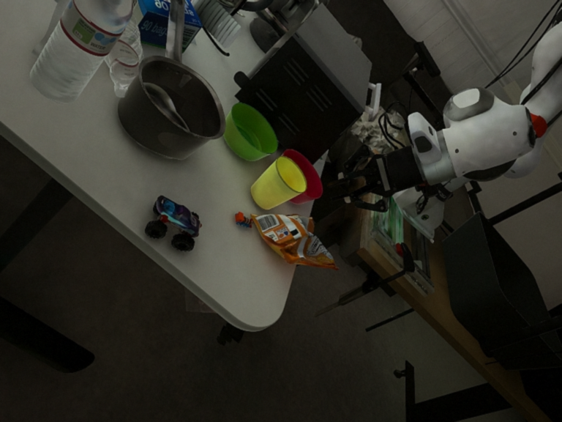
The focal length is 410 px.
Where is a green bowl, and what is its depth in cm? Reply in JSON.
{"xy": [244, 121], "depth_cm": 84.5}
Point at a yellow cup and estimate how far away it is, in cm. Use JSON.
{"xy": [277, 190], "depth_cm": 70.8}
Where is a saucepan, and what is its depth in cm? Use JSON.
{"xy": [170, 96], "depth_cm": 68.9}
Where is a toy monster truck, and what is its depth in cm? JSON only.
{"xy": [179, 212], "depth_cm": 53.6}
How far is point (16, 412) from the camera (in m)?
0.959
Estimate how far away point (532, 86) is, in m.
0.805
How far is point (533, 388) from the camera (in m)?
1.335
